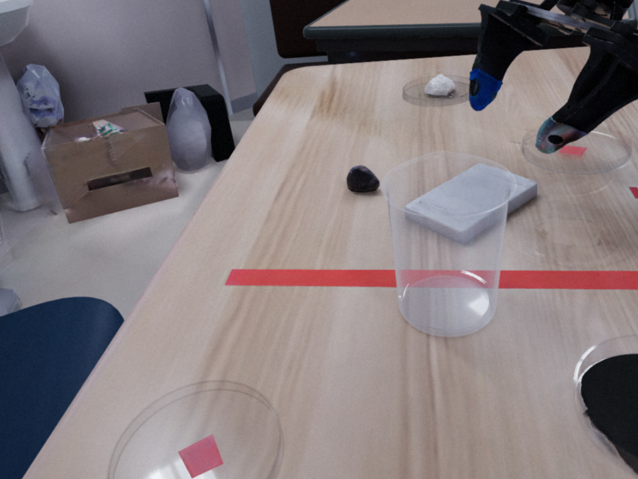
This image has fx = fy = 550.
### Of the dark mineral seen at column 357, row 181 and point column 329, row 283, which sits deeper in the scene?
dark mineral seen at column 357, row 181

### Of point column 25, row 349 and the clear plastic beaker seen at column 471, row 209, which sits deeper in the scene?
point column 25, row 349

### Of the clear petri dish seen at column 221, row 470 and point column 129, row 183, which sits deeper in the scene?
point column 129, row 183

### Of point column 404, row 474 and point column 233, row 218, which sits deeper in the scene?
point column 233, row 218

### Of point column 150, row 195 and point column 87, row 474, which sits deeper in the scene?
point column 150, row 195

### Between the clear petri dish seen at column 221, row 470 and the dark mineral seen at column 357, row 181, what's the distance? Measure in m.
0.289

